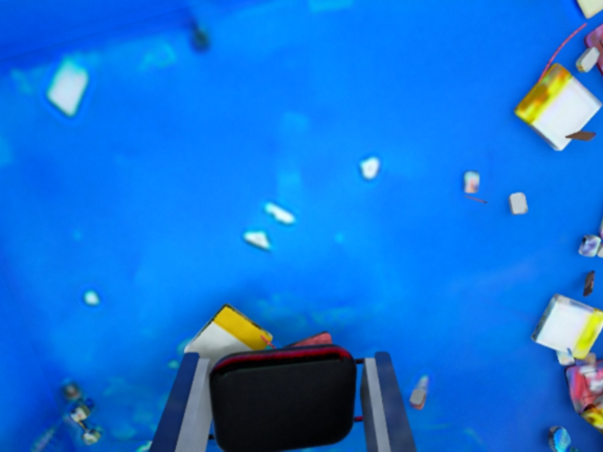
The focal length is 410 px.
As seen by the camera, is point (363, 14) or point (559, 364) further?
point (559, 364)

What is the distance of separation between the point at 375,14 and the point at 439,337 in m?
0.11

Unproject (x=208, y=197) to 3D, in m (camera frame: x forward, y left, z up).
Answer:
(0.134, 0.030, 0.009)

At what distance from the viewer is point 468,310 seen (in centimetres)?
14.2

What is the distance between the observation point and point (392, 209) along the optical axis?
0.443ft

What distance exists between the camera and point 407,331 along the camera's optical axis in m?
0.14

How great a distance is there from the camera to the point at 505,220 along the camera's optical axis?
5.35 inches

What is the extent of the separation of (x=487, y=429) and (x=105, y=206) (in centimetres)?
15.8

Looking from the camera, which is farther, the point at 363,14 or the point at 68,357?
the point at 68,357

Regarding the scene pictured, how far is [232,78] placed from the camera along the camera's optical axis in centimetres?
12.7

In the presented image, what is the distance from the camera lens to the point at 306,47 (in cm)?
12.5

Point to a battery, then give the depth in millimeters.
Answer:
[579,332], 140 millimeters

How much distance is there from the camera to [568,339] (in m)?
0.14

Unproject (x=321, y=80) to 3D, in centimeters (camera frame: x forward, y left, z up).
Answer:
(12.7, -0.6, 4.6)

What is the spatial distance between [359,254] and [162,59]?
0.290 ft

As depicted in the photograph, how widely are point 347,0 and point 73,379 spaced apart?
15.8 centimetres

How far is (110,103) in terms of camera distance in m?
0.13

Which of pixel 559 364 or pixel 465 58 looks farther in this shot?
pixel 559 364
